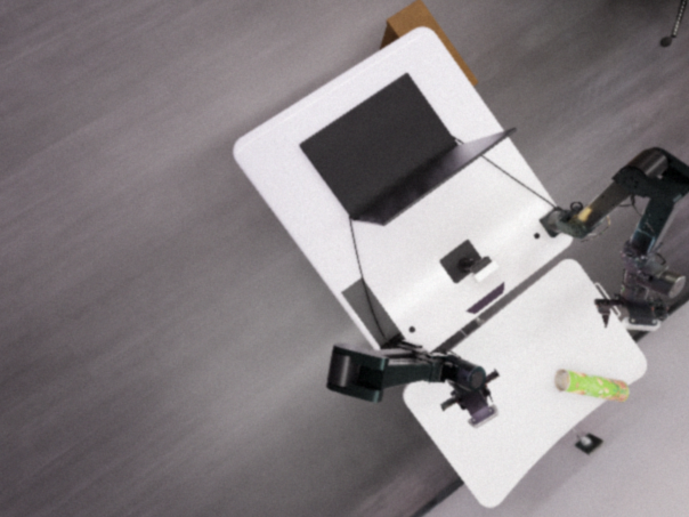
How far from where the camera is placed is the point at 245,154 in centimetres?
104.6

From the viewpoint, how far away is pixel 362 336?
1783 millimetres

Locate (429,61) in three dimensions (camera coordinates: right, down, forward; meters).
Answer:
(0.250, -0.577, 1.110)

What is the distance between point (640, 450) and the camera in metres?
1.327

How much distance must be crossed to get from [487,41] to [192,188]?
1.651 metres

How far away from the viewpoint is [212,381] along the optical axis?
1.708 meters

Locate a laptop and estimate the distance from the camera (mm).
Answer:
(362, 152), 1053 mm

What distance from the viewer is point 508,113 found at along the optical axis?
1927mm

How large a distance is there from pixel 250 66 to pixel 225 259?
0.919 meters

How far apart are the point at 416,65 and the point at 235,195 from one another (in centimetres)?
101.5

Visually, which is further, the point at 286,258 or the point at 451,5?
the point at 451,5

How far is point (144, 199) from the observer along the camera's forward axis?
1735 mm

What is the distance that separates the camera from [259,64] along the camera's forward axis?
182.4 centimetres

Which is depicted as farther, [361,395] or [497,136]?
[497,136]

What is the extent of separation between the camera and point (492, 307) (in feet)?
6.075

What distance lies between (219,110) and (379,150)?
3.515 feet

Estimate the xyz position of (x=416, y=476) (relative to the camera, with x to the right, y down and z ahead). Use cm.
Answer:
(34.6, 104.3, 176.2)

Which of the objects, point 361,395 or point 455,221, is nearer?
point 361,395
